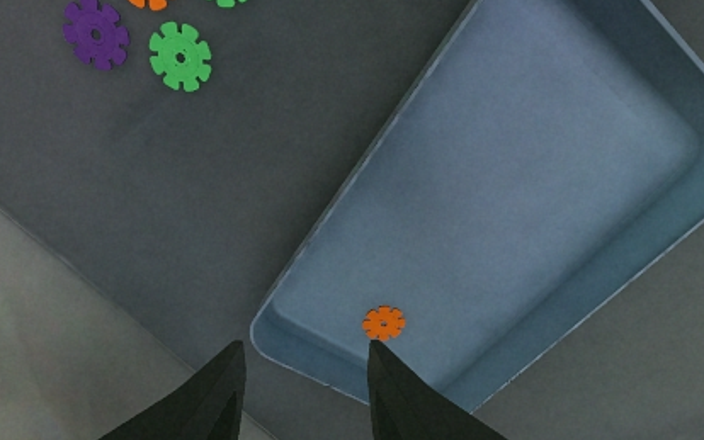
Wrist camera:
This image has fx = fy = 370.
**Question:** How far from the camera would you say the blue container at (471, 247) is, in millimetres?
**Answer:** 264

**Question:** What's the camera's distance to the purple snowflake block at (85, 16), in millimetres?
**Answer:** 193

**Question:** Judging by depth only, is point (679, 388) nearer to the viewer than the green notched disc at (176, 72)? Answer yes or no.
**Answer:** no

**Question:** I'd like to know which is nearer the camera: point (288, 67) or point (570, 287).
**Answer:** point (288, 67)

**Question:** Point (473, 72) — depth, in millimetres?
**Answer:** 223

